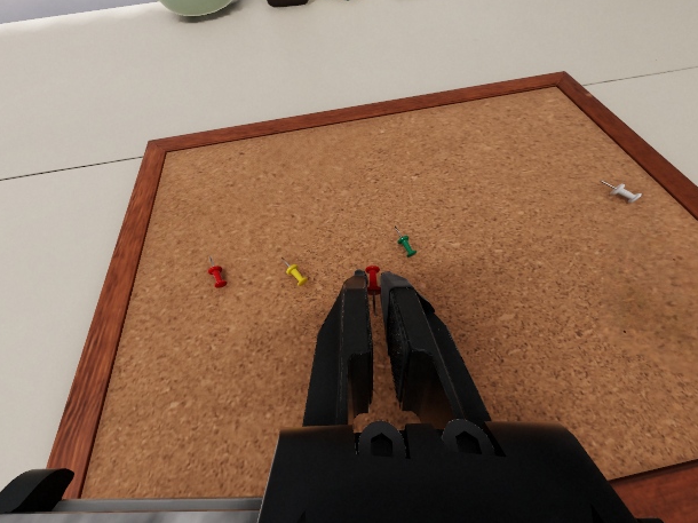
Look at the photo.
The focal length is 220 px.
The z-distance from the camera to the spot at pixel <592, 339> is 114 millimetres.
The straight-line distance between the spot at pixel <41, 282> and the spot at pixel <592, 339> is 356 millimetres.
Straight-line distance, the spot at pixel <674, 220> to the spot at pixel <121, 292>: 355 millimetres.
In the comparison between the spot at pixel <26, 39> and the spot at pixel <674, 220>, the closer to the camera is the spot at pixel <674, 220>.
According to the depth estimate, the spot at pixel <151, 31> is 341 millimetres from the camera.
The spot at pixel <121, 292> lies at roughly 143 millimetres from the camera.
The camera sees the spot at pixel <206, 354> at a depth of 125 millimetres.
